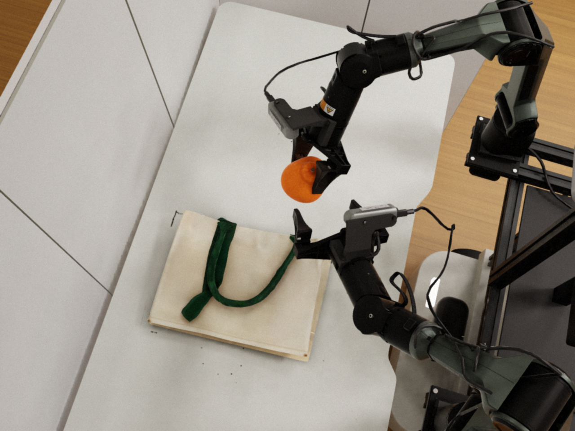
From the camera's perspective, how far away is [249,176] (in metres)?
1.38

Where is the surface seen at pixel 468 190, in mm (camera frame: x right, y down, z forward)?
(644, -89, 2215)

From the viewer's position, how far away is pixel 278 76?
1.48m

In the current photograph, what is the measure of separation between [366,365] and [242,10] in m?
0.90

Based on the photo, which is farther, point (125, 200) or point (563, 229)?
point (125, 200)

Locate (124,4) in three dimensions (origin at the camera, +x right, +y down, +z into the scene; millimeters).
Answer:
(-275, -356, 1050)

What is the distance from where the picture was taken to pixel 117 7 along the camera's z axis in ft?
3.38

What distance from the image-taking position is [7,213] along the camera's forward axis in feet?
2.85

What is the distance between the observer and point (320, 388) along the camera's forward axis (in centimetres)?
122.7

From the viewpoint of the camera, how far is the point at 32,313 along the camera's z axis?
1001 mm

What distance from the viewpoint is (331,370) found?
124.1 cm

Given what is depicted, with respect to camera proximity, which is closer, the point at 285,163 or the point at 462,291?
the point at 285,163

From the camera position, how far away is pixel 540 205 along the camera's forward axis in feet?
4.47

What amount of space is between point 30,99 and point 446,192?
163.6 centimetres

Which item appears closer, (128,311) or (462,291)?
(128,311)

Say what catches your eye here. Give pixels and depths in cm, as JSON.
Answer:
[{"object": "orange", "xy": [294, 174], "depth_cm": 111.1}, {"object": "cream bag", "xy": [237, 306], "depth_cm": 124.2}]

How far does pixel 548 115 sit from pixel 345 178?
1.31m

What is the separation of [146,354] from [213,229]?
28.3cm
